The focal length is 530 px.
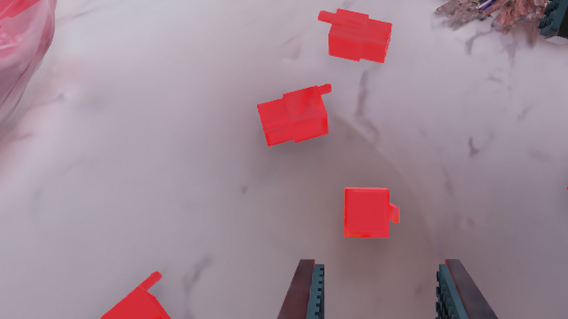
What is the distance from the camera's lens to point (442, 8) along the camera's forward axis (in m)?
0.269

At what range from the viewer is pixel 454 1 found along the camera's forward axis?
0.269 meters

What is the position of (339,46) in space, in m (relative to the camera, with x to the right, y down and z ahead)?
(0.028, -0.056, 0.256)

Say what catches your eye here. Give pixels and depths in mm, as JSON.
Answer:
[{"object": "red plastic connector housing", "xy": [359, 44], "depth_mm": 249}]

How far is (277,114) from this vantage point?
23.4 cm

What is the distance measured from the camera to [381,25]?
25.1 centimetres

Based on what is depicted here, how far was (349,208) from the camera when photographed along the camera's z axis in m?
0.213

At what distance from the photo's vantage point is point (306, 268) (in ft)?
0.542

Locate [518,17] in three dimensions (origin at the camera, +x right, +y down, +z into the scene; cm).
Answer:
(12.5, -7.6, 26.3)

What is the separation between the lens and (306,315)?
14.0cm

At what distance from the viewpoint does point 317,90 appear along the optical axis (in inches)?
9.28
